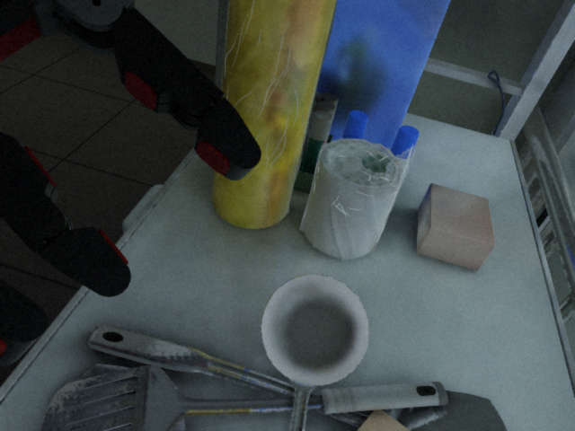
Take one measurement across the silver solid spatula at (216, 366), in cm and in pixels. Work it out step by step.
True size ≈ 18.1 cm
Edge pixels: (90, 334), (294, 387)
Size in the image = √((294 - 90)² + (387 - 334)²) = 211 px
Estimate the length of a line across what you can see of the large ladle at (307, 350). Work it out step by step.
True size ≈ 8.9 cm
Edge pixels: (271, 362), (369, 332)
Size in the image = √((369 - 271)² + (362 - 332)²) = 102 px
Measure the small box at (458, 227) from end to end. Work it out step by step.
True size ≈ 9.9 cm
Edge pixels: (417, 216), (494, 238)
Size in the image = √((494 - 417)² + (238 - 216)²) = 80 px
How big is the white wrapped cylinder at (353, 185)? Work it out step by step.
True size ≈ 13.5 cm
Edge pixels: (327, 254), (371, 142)
Size in the image = √((371 - 327)² + (254 - 142)²) = 120 px
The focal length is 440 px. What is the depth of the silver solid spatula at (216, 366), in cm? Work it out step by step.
Depth = focal length × true size / size in the image = 440 × 18.1 / 211 = 37.7 cm
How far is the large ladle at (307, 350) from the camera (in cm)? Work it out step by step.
Depth = focal length × true size / size in the image = 440 × 8.9 / 102 = 38.4 cm
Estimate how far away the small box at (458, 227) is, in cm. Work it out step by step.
Depth = focal length × true size / size in the image = 440 × 9.9 / 80 = 54.5 cm
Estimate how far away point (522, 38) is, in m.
0.892
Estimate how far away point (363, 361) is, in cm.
41.7
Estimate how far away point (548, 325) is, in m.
0.487
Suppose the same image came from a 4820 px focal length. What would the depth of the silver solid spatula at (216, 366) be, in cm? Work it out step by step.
Depth = focal length × true size / size in the image = 4820 × 18.1 / 211 = 413.5 cm
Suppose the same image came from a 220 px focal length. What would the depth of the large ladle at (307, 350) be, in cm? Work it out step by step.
Depth = focal length × true size / size in the image = 220 × 8.9 / 102 = 19.2 cm
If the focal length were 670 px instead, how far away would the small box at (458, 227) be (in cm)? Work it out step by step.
Depth = focal length × true size / size in the image = 670 × 9.9 / 80 = 82.9 cm
